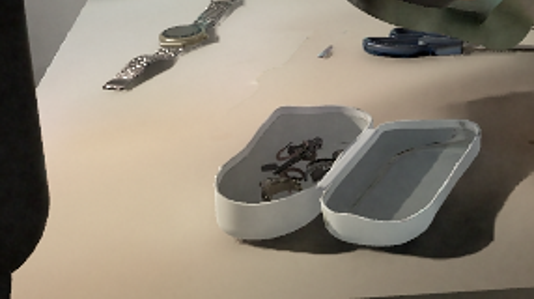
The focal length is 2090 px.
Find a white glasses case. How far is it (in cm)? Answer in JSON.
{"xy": [393, 199], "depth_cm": 121.1}
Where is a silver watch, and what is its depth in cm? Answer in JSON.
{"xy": [189, 32], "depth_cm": 152.4}
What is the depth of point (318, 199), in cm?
119.0
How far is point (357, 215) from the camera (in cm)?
114.6
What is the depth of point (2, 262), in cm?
89.8
